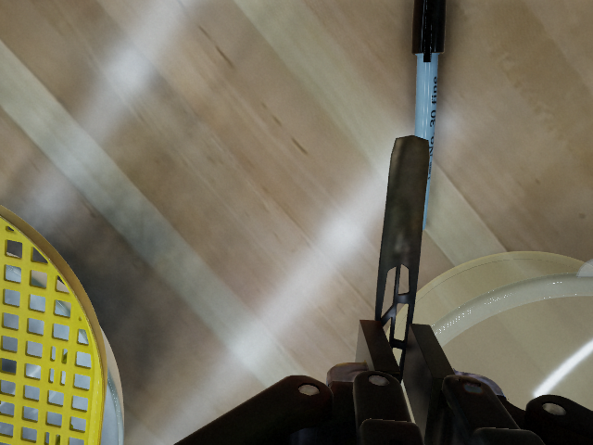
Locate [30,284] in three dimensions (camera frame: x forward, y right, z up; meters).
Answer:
(0.201, -0.109, -0.025)

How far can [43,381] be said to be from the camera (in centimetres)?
21.1

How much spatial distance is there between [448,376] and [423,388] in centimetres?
1.8

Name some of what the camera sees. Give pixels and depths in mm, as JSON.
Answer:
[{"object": "dark metal utensil", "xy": [408, 254], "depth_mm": 160}, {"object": "yellow strainer", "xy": [54, 270], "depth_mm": 197}]

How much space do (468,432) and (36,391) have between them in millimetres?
277

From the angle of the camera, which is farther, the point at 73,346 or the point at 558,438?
the point at 73,346

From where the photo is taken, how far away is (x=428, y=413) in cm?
13.0

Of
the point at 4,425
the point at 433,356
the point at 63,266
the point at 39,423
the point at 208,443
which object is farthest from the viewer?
the point at 4,425

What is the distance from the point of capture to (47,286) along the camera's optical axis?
0.199 meters

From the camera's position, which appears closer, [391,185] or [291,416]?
[291,416]

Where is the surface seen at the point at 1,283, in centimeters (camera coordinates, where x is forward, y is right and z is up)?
(20.1, -12.1, -2.5)

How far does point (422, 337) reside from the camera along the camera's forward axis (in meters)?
0.152

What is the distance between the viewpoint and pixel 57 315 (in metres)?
0.203

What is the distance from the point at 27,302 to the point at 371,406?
6.22 inches

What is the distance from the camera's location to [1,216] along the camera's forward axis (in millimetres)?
180

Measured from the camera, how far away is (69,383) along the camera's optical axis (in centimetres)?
21.0

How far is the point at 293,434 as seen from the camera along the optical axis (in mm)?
112

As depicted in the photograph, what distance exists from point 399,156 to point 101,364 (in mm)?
139
